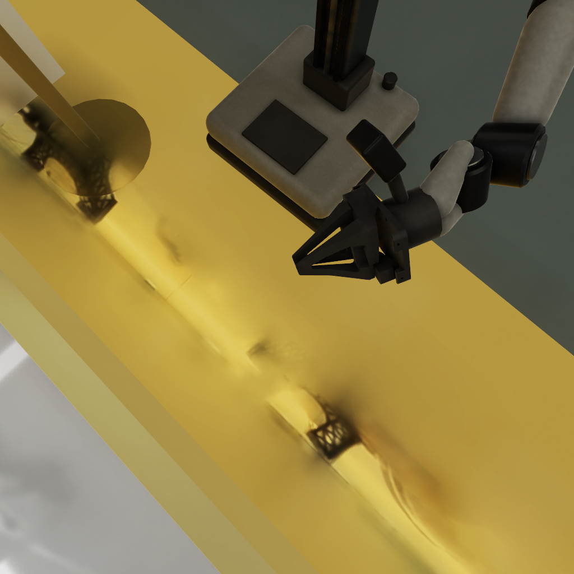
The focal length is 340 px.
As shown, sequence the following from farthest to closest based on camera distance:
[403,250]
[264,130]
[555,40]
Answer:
[264,130]
[555,40]
[403,250]

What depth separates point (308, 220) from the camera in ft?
3.355

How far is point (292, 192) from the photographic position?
0.962 meters

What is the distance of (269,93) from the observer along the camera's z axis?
1006 millimetres

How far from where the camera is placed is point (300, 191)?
0.948 meters

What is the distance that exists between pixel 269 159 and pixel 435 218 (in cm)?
72.4

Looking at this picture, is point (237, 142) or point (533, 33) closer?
point (533, 33)

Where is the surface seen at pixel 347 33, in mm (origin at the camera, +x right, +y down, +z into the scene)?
(139, -579, 784)

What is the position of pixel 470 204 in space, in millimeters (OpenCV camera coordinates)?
(192, -87, 360)

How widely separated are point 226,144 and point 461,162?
81.8 cm

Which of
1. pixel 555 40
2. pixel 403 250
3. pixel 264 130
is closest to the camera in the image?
pixel 403 250

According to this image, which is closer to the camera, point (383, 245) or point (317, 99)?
point (383, 245)

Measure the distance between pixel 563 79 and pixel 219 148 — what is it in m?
0.908

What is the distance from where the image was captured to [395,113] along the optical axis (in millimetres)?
986

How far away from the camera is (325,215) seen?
96.9cm

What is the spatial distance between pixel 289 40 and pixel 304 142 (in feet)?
1.185

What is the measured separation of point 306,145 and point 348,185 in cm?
16.3

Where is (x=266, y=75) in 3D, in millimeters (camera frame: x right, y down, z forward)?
(-61, -627, 1019)

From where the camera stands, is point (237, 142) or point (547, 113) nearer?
point (547, 113)

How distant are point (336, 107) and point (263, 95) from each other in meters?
0.217

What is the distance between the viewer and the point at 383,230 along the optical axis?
0.348m

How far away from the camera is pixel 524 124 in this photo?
1.146ft

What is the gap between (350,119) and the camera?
984 millimetres
